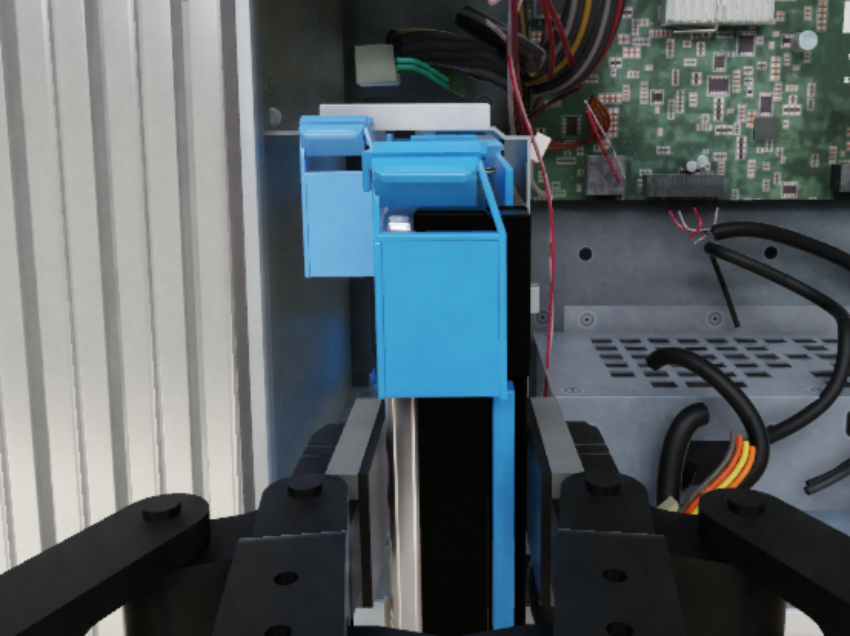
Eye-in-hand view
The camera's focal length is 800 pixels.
<question>Could you tell me how far to the left or right the cable at (760, 452) is from the fingers, in centimeters? Round it. Leave out the unit. Positive means left.</question>
<answer>-9</answer>
<question>Tool tip moves 20 cm along its heading. Still short of the cable at (760, 452) afterwards? Yes or no?</question>
<answer>No</answer>
